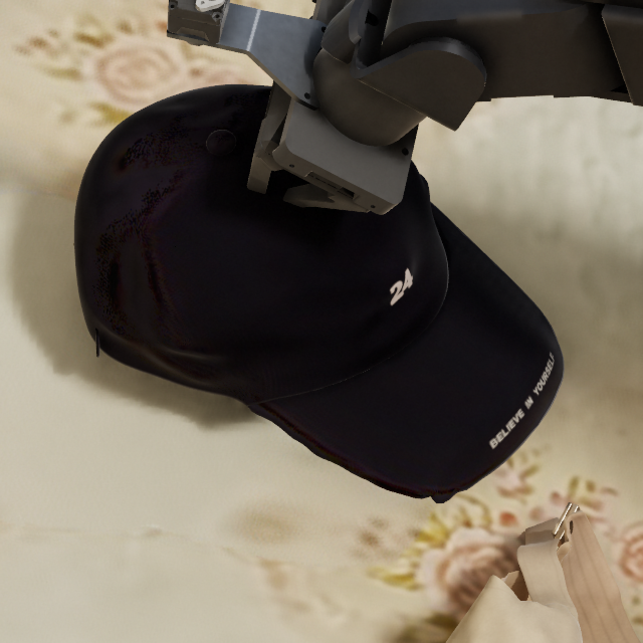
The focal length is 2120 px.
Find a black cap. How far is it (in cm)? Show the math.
Position in the image: (292, 328)
Opposite edges: (83, 175), (557, 393)
Size in the image = √((557 − 83)² + (393 − 175)²) = 522 px
Physical size ≈ 27.6 cm
Distance from the camera = focal length × physical size / size in the image = 2120 × 27.6 / 522 = 112.1 cm
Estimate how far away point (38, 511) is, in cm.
114.7
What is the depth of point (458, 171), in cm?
127.6
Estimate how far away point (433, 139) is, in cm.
128.5
